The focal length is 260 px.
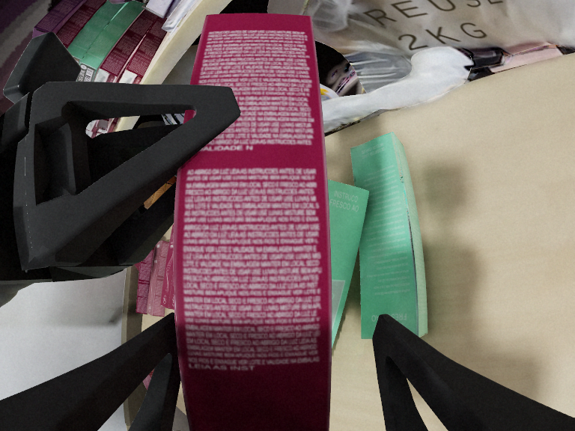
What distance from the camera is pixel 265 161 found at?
81 mm

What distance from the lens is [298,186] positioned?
0.263 feet

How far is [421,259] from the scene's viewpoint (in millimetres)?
188

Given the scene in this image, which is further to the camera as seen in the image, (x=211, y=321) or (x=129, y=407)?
(x=129, y=407)

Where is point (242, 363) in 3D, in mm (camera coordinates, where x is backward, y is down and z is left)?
(-70, 45, 14)

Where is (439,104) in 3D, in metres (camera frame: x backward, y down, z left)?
(-0.218, -0.112, -0.153)

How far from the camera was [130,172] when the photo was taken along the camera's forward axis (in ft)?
0.220

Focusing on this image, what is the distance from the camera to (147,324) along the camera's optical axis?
0.582 meters

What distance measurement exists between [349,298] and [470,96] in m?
0.233

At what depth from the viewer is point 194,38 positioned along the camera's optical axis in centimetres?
18.0

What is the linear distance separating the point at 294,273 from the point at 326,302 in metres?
0.013

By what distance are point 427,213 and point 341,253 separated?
0.084 meters

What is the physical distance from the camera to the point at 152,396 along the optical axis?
62mm

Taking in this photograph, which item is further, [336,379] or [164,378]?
[336,379]

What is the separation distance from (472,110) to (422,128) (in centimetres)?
5.6

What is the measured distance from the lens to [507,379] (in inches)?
4.55

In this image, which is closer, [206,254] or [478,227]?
[206,254]
